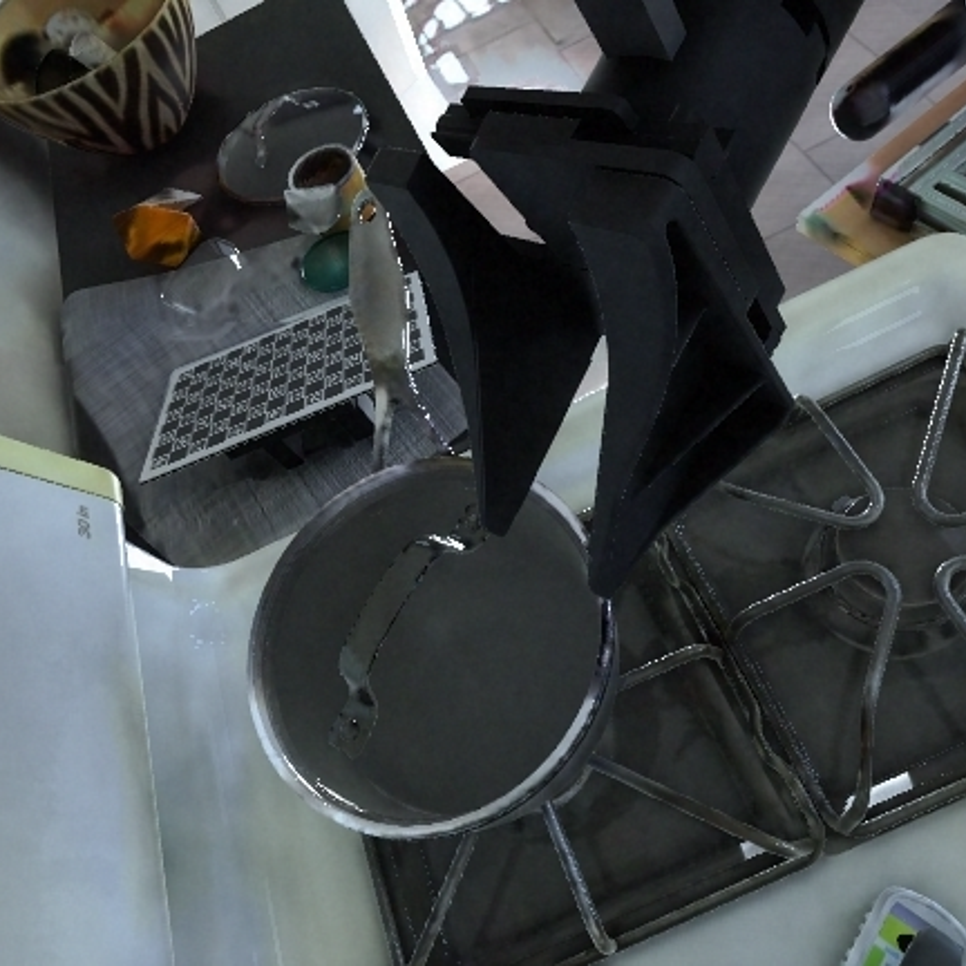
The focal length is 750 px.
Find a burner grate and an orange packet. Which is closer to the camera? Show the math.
Burner grate: at (801, 859), depth ~ 35.7 cm
Orange packet: at (146, 233), depth ~ 86.9 cm
Compare the depths: 35.7 < 86.9
Closer: burner grate
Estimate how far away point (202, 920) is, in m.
0.38
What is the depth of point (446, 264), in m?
0.20
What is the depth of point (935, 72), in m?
0.71
